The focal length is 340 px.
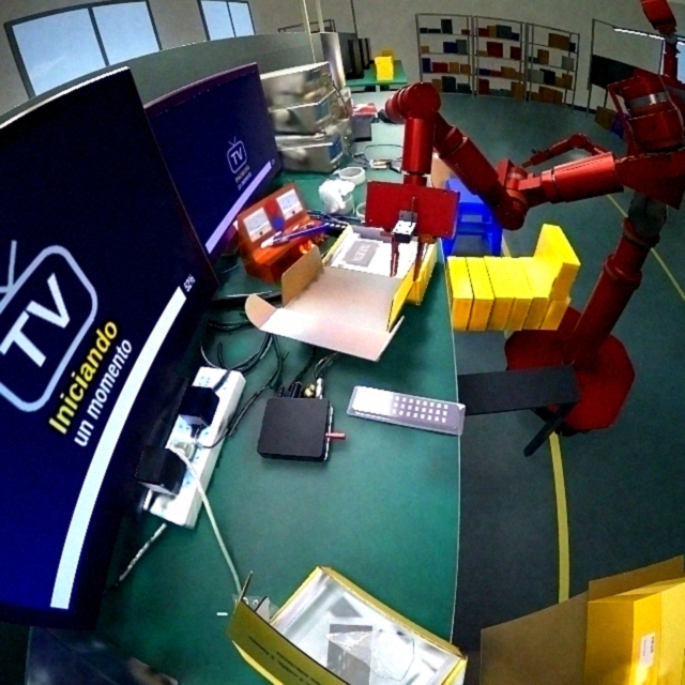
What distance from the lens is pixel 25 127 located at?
0.207 metres

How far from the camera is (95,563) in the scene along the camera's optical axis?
1.051 feet

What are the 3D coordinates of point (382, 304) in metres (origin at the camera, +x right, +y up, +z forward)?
(0.070, 0.066, 0.585)

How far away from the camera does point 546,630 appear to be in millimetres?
403

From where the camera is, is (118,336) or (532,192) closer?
(118,336)

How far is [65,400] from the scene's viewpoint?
0.321 meters

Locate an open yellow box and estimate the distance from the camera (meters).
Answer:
[245,628], 0.184 meters

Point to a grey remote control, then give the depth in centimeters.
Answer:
[394, 411], 52.3 centimeters

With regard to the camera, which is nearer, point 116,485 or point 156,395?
point 116,485

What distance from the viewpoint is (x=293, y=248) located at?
0.780m

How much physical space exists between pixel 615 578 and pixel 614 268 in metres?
0.849

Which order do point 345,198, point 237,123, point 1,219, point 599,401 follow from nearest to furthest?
point 1,219
point 237,123
point 345,198
point 599,401

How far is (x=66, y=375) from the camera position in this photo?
1.065 ft

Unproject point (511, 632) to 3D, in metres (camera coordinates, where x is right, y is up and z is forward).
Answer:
(0.321, -0.552, 0.424)

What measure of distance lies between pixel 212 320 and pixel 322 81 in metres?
1.004

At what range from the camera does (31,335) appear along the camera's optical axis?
27.1 cm

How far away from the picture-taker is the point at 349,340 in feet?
1.706

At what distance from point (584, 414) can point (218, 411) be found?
121.1 centimetres

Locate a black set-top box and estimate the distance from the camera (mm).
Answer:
[292, 428], 518 mm

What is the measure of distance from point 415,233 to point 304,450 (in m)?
0.371
